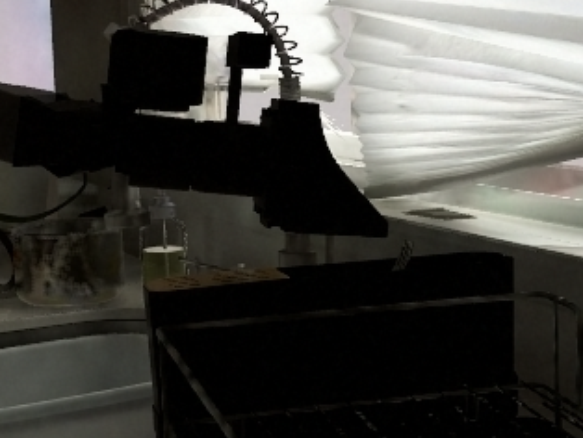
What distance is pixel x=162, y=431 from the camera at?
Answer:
About 1031 mm
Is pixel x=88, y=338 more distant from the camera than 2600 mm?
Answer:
No
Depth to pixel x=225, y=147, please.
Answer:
About 1027 mm
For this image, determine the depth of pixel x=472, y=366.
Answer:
About 1088 mm
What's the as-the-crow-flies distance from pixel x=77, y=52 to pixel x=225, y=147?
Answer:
About 1652 mm
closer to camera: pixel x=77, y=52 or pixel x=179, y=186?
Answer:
Pixel x=179, y=186
